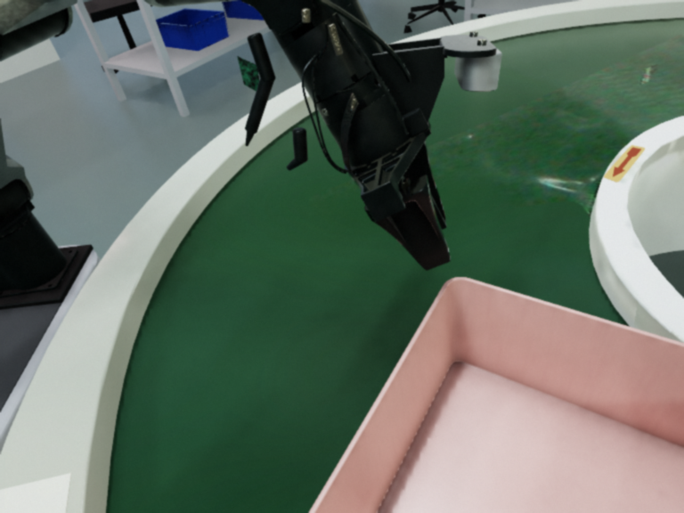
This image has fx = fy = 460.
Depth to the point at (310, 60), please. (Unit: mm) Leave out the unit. 279
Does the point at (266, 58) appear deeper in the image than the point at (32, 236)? no
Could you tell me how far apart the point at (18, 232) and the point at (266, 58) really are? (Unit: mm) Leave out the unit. 454
